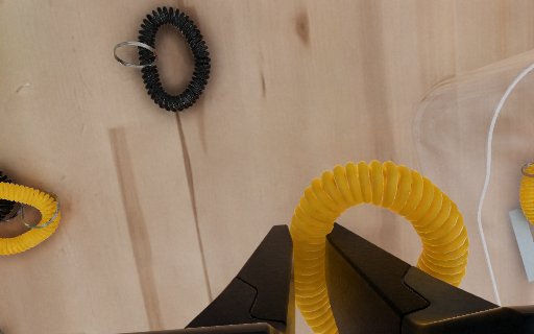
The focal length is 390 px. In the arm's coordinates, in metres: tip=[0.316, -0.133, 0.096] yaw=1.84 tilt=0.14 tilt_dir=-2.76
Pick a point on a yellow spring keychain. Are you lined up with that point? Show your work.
Yellow spring keychain: at (46, 223)
Going straight down, the gripper lands at: (279, 161)
Offset right in the picture ≈ -0.144 m
Offset up in the picture ≈ -0.026 m
Picture right, in the arm's axes = (cos(yaw), sin(yaw)) = (cos(1.84), sin(1.84)) = (-0.266, 0.964)
Picture up, in the arm's axes = (-sin(yaw), cos(yaw)) = (-0.964, -0.266)
Move = offset right × picture right + offset up × picture up = -0.144 × (-0.266, 0.964) + (-0.026) × (-0.964, -0.266) = (0.063, -0.132) m
Goal = tip + move = (0.316, -0.133) + (0.063, -0.132) = (0.379, -0.265) m
Distance to move = √(0.063² + (-0.132)²) = 0.146 m
Lined up (within 0.02 m)? 0.146 ≥ 0.02, so no
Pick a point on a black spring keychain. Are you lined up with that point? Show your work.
Black spring keychain: at (193, 39)
Going straight down, the gripper lands at: (279, 161)
Offset right in the picture ≈ -0.046 m
Offset up in the picture ≈ 0.077 m
Picture right, in the arm's axes = (cos(yaw), sin(yaw)) = (cos(1.84), sin(1.84)) = (-0.266, 0.964)
Picture up, in the arm's axes = (-sin(yaw), cos(yaw)) = (-0.964, -0.266)
Move = offset right × picture right + offset up × picture up = -0.046 × (-0.266, 0.964) + 0.077 × (-0.964, -0.266) = (-0.062, -0.065) m
Goal = tip + move = (0.316, -0.133) + (-0.062, -0.065) = (0.254, -0.198) m
Distance to move = √((-0.062)² + (-0.065)²) = 0.090 m
Lined up (within 0.02 m)? 0.090 ≥ 0.02, so no
